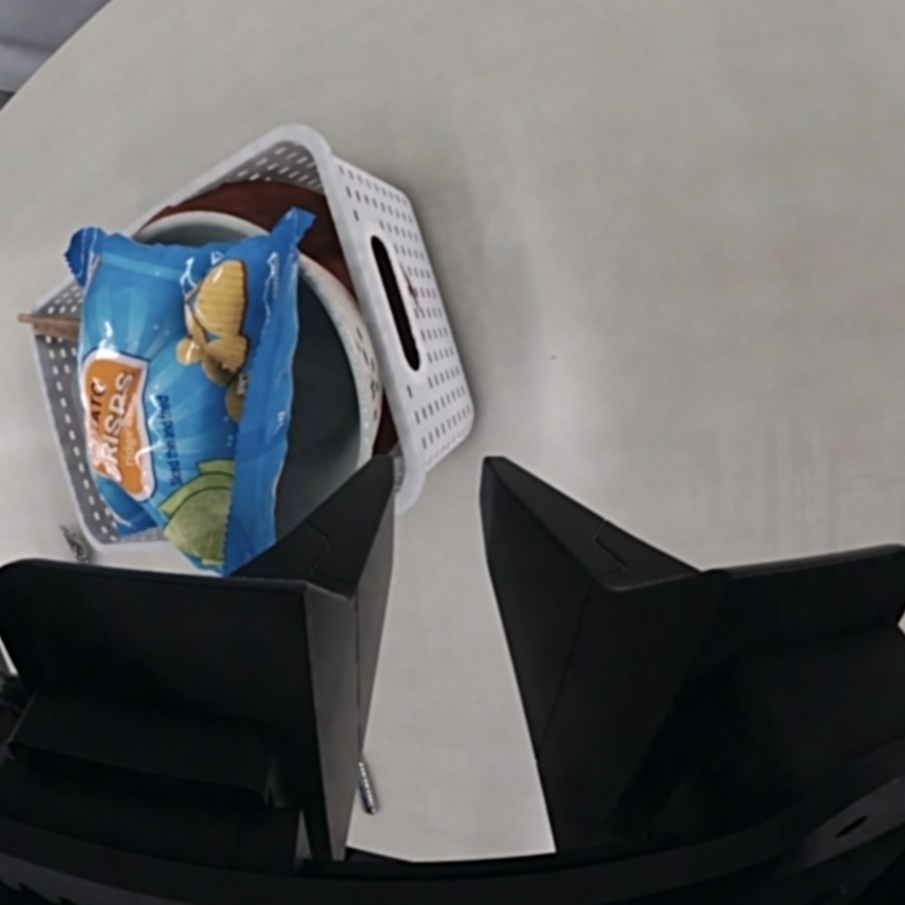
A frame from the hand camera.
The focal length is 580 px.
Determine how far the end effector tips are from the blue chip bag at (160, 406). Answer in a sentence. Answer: The distance from the fingertips to the blue chip bag at (160, 406) is 83 mm.
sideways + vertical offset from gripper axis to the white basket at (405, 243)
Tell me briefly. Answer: It's 2 mm to the left and 28 mm up.
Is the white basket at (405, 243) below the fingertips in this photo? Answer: No.
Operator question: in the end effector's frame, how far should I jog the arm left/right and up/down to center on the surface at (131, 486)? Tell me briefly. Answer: Move 87 mm to the left and 29 mm down.
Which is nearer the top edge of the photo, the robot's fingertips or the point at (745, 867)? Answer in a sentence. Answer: The robot's fingertips are nearer the top of the photo than the point at (745, 867).
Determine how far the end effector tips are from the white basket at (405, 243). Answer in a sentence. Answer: The distance from the fingertips to the white basket at (405, 243) is 158 mm.
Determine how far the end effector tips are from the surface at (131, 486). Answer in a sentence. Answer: The distance from the fingertips to the surface at (131, 486) is 100 mm.
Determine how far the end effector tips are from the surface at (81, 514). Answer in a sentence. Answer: The distance from the fingertips to the surface at (81, 514) is 257 mm.
